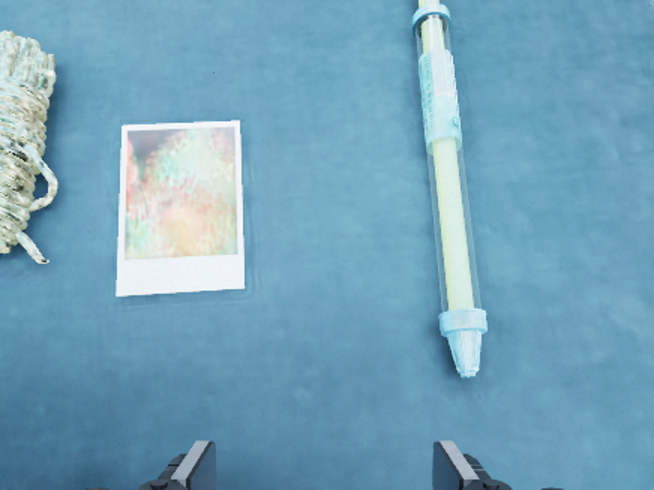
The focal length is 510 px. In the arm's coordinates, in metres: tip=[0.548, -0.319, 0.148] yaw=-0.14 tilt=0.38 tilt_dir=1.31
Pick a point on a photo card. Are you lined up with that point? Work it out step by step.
Photo card: pixel (186, 194)
Spot straight below the gripper: (313, 456)
Error right in the picture ~ -0.096 m
Error up in the picture ~ 0.189 m
Picture right, in the arm's axes = (cos(yaw), sin(yaw)) = (cos(-0.14), sin(-0.14)) = (0.990, -0.140)
Picture up, in the arm's axes = (-sin(yaw), cos(yaw)) = (0.140, 0.990)
Move = error right * picture right + error up * picture up = -0.096 * (0.990, -0.140) + 0.189 * (0.140, 0.990) = (-0.069, 0.201) m
New position = tip + move = (0.548, -0.319) + (-0.069, 0.201) = (0.479, -0.118) m
Distance to move = sqrt((-0.069)**2 + 0.201**2) = 0.213 m
Lined up (within 0.02 m)? 0.213 >= 0.02, so no
